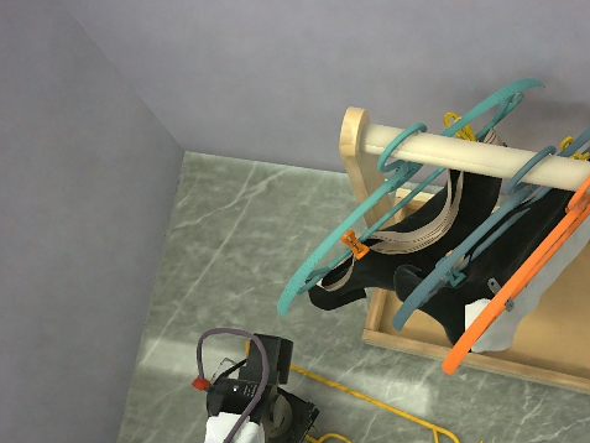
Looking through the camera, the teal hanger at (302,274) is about 0.9 m away.
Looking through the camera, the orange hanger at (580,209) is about 0.8 m away.
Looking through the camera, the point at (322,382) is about 1.3 m away.
